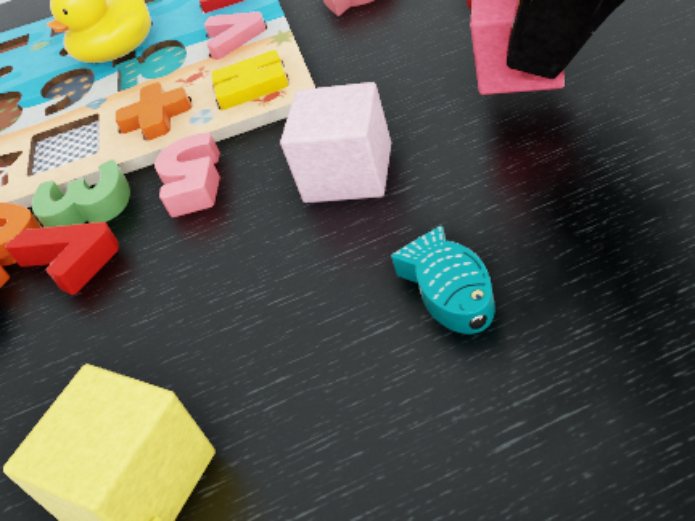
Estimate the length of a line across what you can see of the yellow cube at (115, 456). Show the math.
Physical size ~ 4.7 cm
Edge pixels: (41, 417), (189, 495)
Size in the image = sqrt((189 - 41)**2 + (495 - 417)**2) = 167 px
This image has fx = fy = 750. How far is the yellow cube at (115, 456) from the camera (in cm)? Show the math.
Distance from the camera = focal length * physical size / size in the image = 750 * 4.7 / 167 = 21.1 cm
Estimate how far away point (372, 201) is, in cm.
29.8
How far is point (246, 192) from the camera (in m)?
0.32
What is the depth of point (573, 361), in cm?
22.9
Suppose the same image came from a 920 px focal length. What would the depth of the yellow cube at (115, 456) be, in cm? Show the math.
Distance from the camera = focal length * physical size / size in the image = 920 * 4.7 / 167 = 25.9 cm
